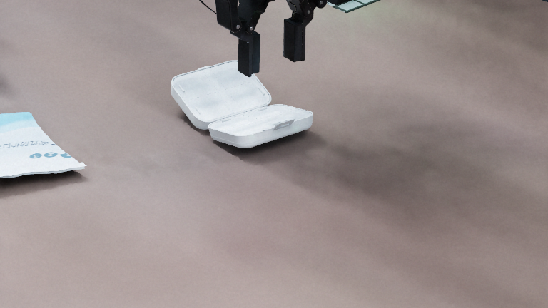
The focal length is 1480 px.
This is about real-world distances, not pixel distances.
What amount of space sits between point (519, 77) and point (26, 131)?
2.059 ft

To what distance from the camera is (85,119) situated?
1.718 m

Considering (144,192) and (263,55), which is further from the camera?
(263,55)

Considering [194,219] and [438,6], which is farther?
[438,6]

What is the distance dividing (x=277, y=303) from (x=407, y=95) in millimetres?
490

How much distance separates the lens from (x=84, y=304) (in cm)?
138.2

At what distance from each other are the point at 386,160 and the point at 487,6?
1.638ft

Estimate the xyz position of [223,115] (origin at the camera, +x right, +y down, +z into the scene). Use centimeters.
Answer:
(-5.8, -4.4, 170.3)

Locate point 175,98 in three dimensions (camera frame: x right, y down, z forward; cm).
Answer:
(-11.4, -6.5, 171.5)

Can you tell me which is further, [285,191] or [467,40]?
[467,40]

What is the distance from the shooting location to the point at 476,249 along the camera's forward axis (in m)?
1.495

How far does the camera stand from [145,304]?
138.5 centimetres

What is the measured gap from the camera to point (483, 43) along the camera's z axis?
6.417 ft

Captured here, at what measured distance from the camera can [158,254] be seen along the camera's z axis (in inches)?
57.66

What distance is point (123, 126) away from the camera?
5.596 ft

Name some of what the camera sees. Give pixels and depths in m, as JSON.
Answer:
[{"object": "white open case", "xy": [242, 98], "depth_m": 1.730}]

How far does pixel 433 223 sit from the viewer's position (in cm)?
153.7

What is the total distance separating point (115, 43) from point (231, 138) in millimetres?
338
